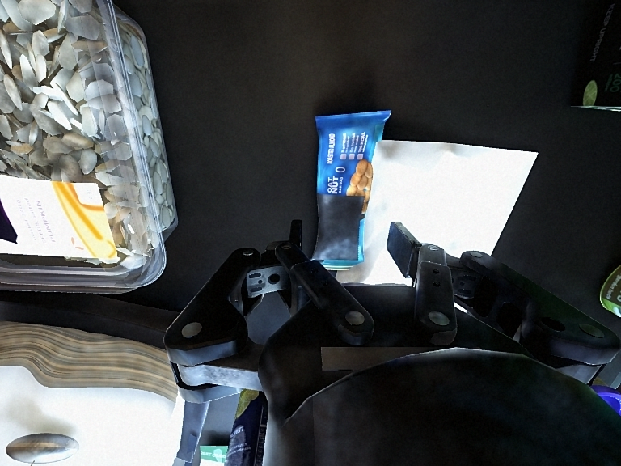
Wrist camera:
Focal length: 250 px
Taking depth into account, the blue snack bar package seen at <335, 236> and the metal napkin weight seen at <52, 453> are 11.2 in apart.
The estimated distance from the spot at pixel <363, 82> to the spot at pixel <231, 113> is 3.9 in.
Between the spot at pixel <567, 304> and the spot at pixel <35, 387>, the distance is 13.1 in.
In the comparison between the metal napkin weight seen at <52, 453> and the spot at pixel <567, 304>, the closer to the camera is the spot at pixel <567, 304>.
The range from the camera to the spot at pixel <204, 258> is 9.3 in.
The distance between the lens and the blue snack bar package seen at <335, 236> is 8.5 in.
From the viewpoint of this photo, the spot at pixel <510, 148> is 7.9 in away.
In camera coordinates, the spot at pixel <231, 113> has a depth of 7.3 in.
